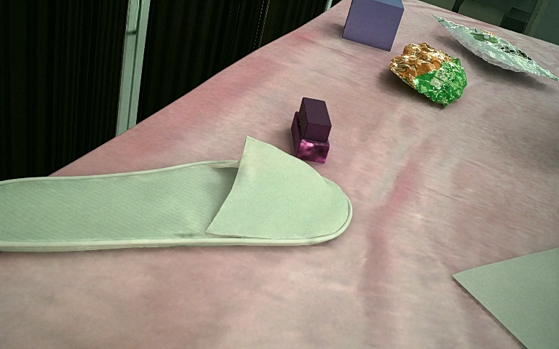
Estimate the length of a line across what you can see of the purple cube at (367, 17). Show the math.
Actual size ≈ 7.8 cm
Opposite edges: (348, 12), (398, 26)
Size in the image = √((398 − 348)² + (26 − 12)²) = 52 px
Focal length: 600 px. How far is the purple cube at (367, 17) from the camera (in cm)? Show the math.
Distance = focal length × actual size ÷ size in the image = 600 × 7.8 ÷ 52 = 90.0 cm
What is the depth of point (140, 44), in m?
1.251
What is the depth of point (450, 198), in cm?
57.6
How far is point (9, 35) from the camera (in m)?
0.790
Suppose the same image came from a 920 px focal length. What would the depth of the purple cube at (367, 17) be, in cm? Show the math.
Distance = focal length × actual size ÷ size in the image = 920 × 7.8 ÷ 52 = 138.0 cm
